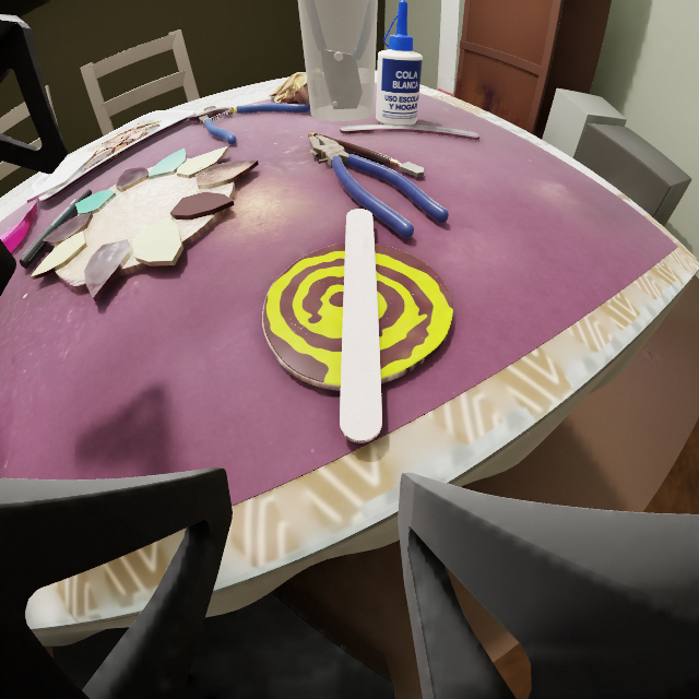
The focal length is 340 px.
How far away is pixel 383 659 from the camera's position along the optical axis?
20.89 inches

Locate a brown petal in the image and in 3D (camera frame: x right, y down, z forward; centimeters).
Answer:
[215,203], at (-11.4, -12.4, 26.0)

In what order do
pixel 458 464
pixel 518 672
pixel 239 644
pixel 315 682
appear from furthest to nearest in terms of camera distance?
pixel 518 672 → pixel 239 644 → pixel 315 682 → pixel 458 464

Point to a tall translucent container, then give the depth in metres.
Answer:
(335, 40), 0.296 metres

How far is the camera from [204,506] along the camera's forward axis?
6.1cm

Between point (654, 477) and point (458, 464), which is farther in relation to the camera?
point (654, 477)

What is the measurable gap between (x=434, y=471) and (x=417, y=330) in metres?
0.077

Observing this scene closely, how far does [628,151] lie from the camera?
841 millimetres

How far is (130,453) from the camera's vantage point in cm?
15.7

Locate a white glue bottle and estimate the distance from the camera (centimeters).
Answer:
[392, 75], 32.5 centimeters

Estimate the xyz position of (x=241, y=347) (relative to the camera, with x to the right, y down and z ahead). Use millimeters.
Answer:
(-63, -1, 194)

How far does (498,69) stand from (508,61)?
10.0 centimetres

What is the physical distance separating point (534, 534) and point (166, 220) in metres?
0.313

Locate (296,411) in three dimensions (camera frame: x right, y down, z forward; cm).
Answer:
(-2.7, 3.1, 17.2)

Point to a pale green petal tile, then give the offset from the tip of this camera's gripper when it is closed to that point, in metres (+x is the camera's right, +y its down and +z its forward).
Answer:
(50,261), offset (-0.280, -0.120, 0.162)

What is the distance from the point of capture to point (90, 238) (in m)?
0.259

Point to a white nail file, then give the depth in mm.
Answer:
(354, 391), 164 mm

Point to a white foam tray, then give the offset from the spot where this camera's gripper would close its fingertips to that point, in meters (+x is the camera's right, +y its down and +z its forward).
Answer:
[175,118], offset (-0.304, -0.450, 0.391)

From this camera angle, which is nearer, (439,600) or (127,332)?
(439,600)

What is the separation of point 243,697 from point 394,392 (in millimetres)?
682

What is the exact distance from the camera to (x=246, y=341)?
0.645 feet

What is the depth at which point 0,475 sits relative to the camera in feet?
0.455

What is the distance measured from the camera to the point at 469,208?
10.73 inches
